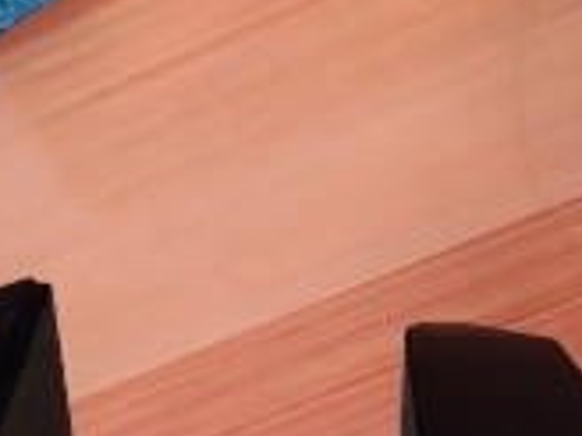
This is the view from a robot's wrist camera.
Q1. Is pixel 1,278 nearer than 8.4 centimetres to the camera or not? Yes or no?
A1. no

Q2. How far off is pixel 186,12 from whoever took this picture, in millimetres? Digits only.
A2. 179

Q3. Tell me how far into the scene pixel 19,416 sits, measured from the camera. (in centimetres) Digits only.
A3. 8

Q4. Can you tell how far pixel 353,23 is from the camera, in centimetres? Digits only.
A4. 18

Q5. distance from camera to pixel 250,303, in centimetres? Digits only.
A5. 20

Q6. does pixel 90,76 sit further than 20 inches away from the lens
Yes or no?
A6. no

